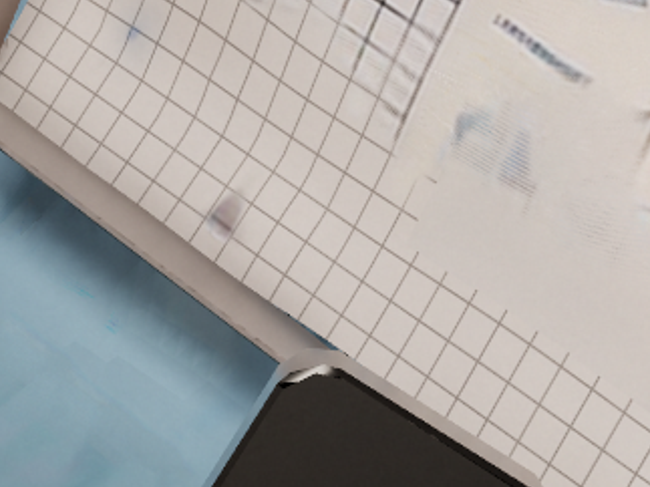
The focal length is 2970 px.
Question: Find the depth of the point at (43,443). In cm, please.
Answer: 76.6cm

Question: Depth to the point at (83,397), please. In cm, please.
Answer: 77.8cm

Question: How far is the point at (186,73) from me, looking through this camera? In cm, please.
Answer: 74.2cm

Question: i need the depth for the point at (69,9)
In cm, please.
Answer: 76.5cm

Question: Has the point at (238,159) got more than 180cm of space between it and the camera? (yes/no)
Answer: No

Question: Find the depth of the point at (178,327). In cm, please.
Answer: 79.7cm

